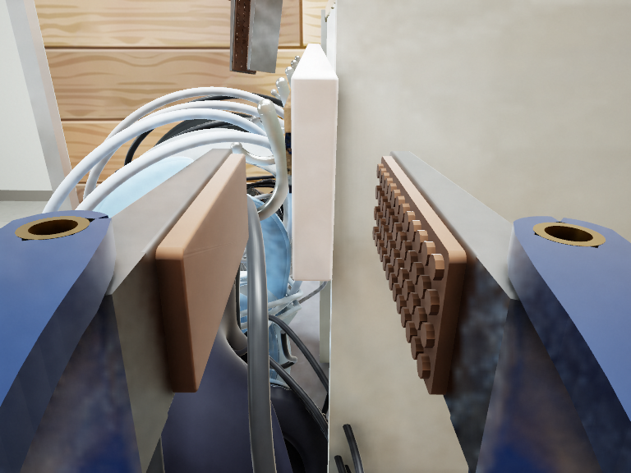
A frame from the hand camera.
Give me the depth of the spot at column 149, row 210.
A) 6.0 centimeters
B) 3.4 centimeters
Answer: A) 6.0 centimeters
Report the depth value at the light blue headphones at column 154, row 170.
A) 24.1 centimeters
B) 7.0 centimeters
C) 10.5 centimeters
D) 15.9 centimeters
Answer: A) 24.1 centimeters
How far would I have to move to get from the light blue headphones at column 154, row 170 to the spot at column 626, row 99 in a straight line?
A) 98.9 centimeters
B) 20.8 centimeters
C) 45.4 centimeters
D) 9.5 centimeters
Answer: B) 20.8 centimeters
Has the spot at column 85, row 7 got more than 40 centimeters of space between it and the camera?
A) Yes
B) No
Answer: A) Yes
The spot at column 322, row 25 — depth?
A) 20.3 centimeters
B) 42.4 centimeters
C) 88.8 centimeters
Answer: B) 42.4 centimeters
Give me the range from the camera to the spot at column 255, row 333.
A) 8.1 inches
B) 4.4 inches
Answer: B) 4.4 inches
